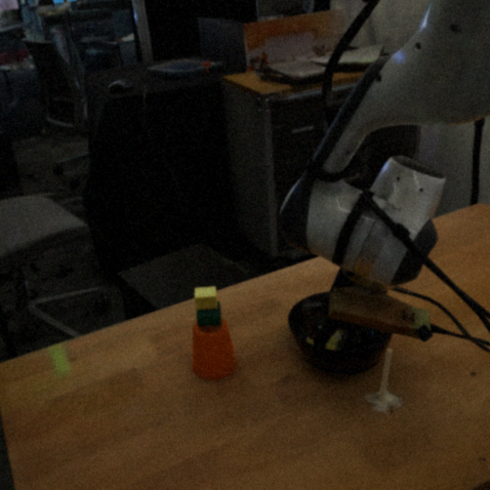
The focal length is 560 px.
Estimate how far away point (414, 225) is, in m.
0.651
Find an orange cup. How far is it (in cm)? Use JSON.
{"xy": [219, 363], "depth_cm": 91.3}
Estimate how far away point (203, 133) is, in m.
2.561
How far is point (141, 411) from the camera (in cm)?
87.7
